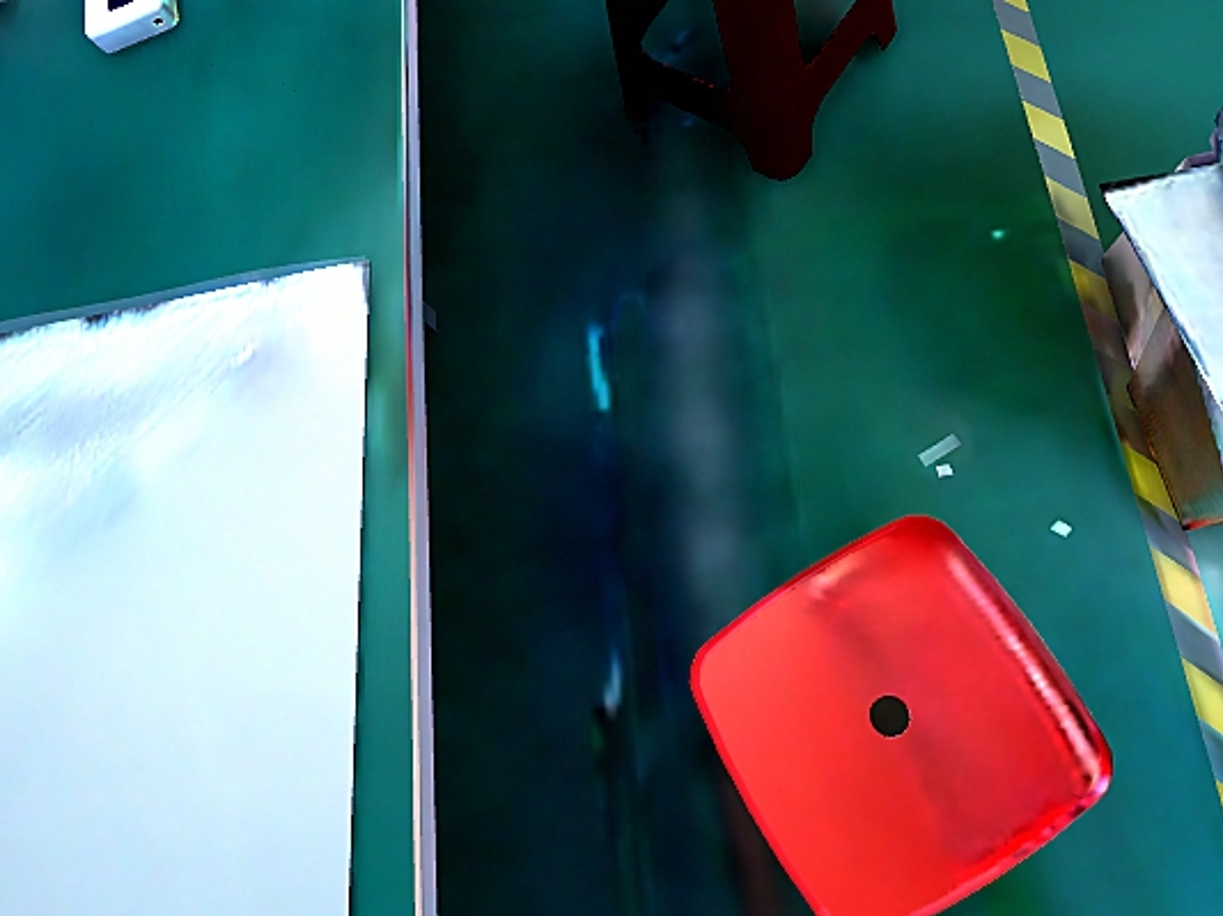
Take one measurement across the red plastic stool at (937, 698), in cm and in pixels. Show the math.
Physical size ≈ 29.5 cm
Edge pixels: (755, 820), (1036, 633)
Size in pixels = √((1036 − 755)² + (820 − 633)²) = 338 px
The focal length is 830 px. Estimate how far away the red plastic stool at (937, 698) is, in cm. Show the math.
Depth = focal length × physical size ÷ size in pixels = 830 × 29.5 ÷ 338 = 72.4 cm
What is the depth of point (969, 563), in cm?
75.0
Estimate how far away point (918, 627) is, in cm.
74.2
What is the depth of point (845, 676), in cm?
74.1
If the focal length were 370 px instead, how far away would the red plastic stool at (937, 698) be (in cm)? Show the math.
Depth = focal length × physical size ÷ size in pixels = 370 × 29.5 ÷ 338 = 32.3 cm
